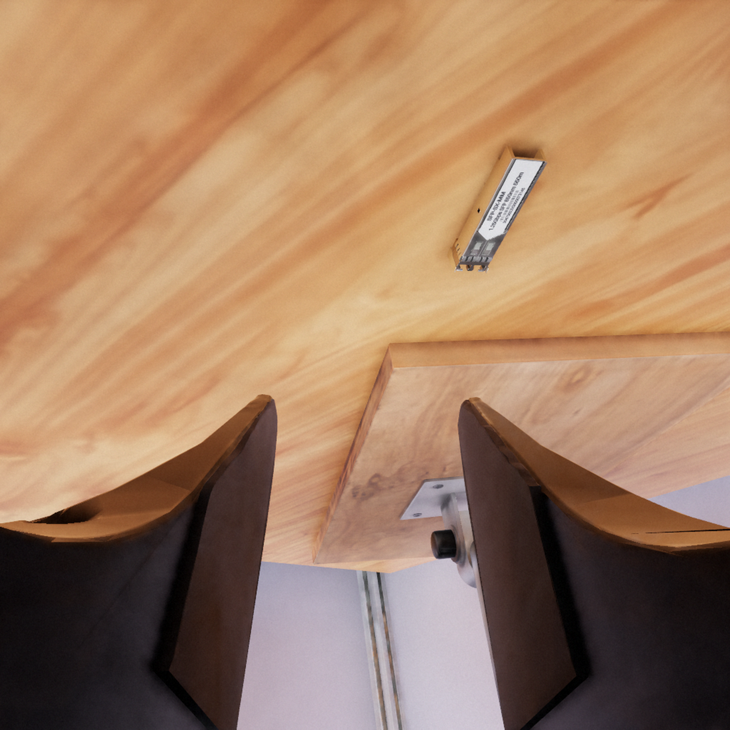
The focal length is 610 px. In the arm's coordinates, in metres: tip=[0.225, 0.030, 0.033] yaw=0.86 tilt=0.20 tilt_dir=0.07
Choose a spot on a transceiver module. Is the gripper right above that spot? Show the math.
Transceiver module: at (502, 204)
Going straight down, the gripper lands at: (327, 132)
Gap right in the picture ≈ 0.059 m
Gap up in the picture ≈ -0.030 m
Picture right, in the arm's axes = (cos(yaw), sin(yaw)) = (cos(0.86), sin(0.86)) = (0.652, 0.758)
Picture up, in the arm's axes = (-sin(yaw), cos(yaw)) = (-0.758, 0.652)
Move = gap right × picture right + gap up × picture up = 0.059 × (0.652, 0.758) + (-0.030) × (-0.758, 0.652) = (0.061, 0.025) m
New position = tip + move = (0.225, 0.030) + (0.061, 0.025) = (0.286, 0.055) m
Length of the move = √(0.061² + 0.025²) = 0.066 m
Lined up (within 0.02 m)? 0.066 ≥ 0.02, so no
